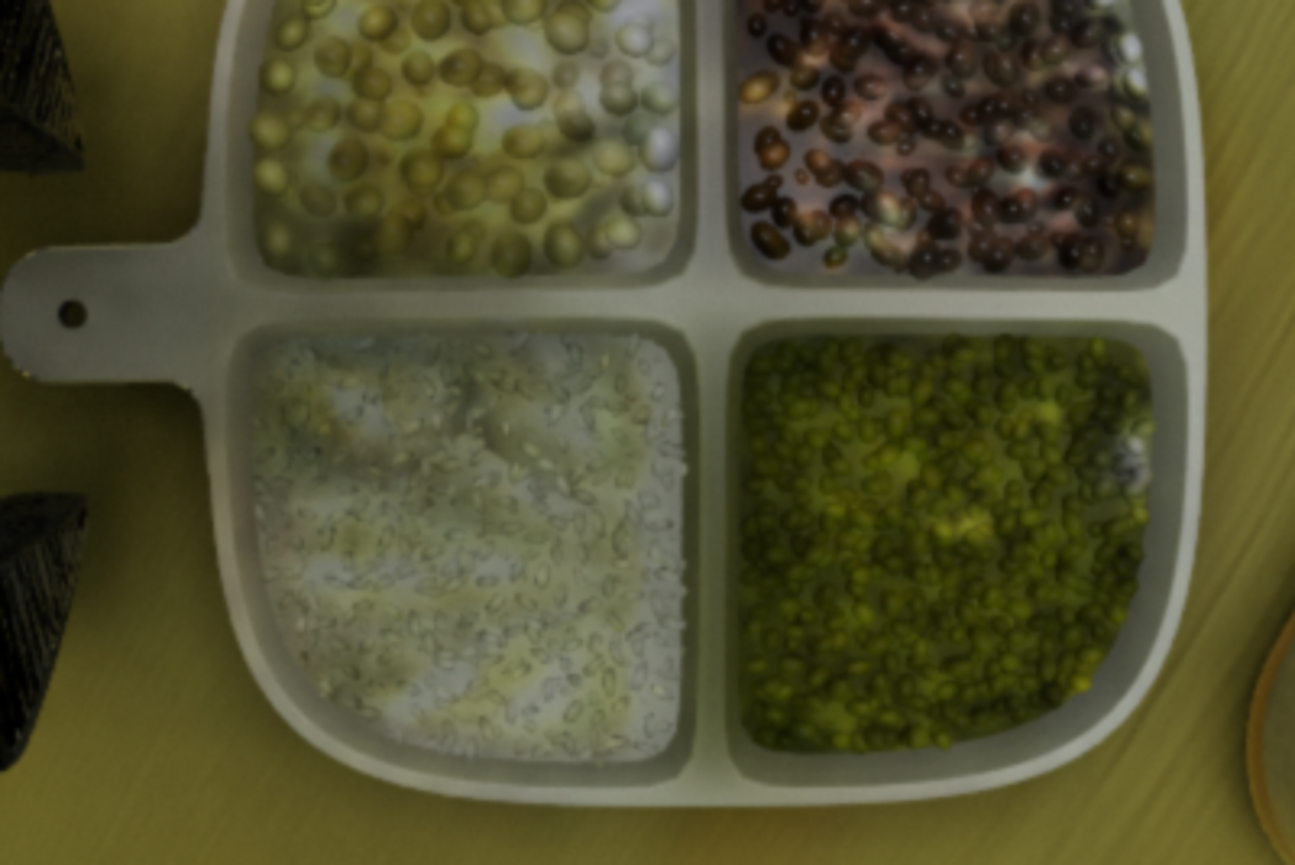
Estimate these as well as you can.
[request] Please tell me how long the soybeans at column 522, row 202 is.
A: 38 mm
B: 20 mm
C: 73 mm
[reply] A: 38 mm
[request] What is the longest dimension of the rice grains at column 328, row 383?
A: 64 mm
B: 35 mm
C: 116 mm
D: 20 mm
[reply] B: 35 mm
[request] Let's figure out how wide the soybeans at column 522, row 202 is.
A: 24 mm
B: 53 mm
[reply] A: 24 mm
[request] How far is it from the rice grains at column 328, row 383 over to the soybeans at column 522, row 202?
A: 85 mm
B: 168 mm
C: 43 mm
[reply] C: 43 mm
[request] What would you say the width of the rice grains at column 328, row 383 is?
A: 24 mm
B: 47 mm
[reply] A: 24 mm
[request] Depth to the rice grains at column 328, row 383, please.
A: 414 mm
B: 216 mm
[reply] B: 216 mm
